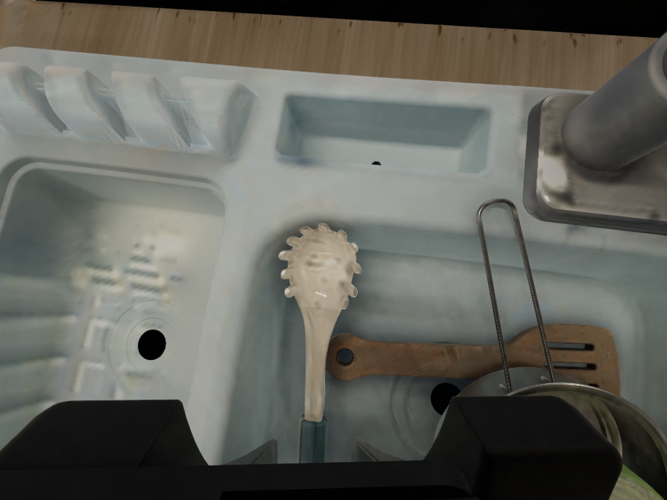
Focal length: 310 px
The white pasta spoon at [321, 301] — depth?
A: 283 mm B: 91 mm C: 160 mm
C
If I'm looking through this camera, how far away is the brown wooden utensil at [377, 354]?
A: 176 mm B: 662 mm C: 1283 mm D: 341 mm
A
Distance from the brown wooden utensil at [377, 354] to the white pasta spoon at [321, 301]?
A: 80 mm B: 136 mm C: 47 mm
C
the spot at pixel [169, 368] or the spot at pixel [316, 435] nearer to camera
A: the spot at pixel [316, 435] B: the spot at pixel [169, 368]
A
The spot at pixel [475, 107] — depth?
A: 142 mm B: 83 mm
A
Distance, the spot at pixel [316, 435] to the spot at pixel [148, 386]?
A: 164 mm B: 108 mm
B
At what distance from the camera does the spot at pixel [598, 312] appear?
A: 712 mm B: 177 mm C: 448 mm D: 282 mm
B
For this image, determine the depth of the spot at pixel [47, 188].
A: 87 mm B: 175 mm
B
